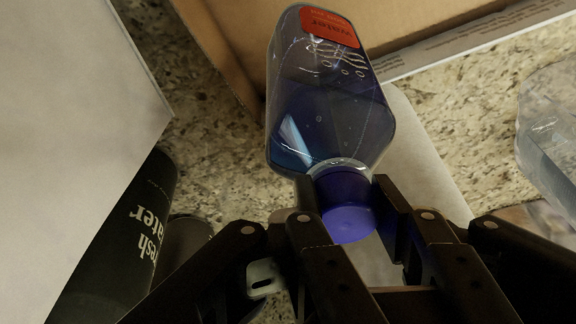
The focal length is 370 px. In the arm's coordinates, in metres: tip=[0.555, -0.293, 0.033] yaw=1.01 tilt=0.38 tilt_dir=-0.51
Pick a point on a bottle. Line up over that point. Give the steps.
Bottle: pixel (325, 125)
Going straight down, the gripper lands at: (319, 103)
Offset right in the image ≈ -0.005 m
Offset up in the image ≈ 0.023 m, ignoring height (the point only appears below the landing spot because of the viewpoint)
Image right, in the arm's axes = (cos(yaw), sin(yaw)) = (cos(1.01), sin(1.01)) = (0.532, 0.847)
Image up, in the arm's axes = (-sin(yaw), cos(yaw)) = (-0.847, 0.532)
Move = offset right × image right + offset up × image up = -0.005 × (0.532, 0.847) + 0.023 × (-0.847, 0.532) = (-0.022, 0.008) m
Target = tip + move = (0.555, -0.293) + (-0.022, 0.008) = (0.533, -0.285) m
Length of the move = √((-0.022)² + 0.008²) = 0.023 m
Lined up to begin with (within 0.02 m)? 0.023 ≥ 0.02, so no
